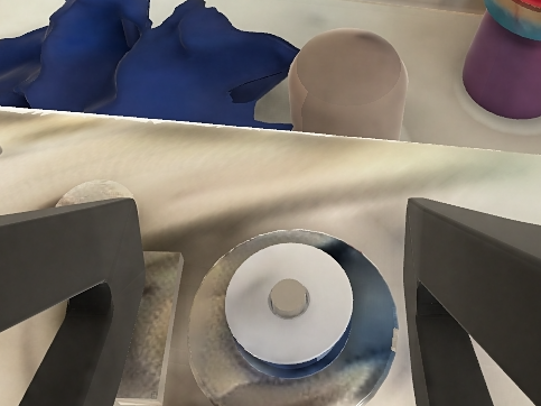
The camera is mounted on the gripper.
- Is the surface at x=334, y=274 left or right of the gripper, and by how much?
- 0.009 metres to the right
- Work out how far left or right the surface at x=192, y=145 is from the claw.
- 0.023 metres to the left
- How far is the surface at x=334, y=274 from where the picture was taken?
- about 0.110 metres
- How far is the surface at x=192, y=145 beyond where the jaws currently end, along the gripper axis?
- about 0.050 metres
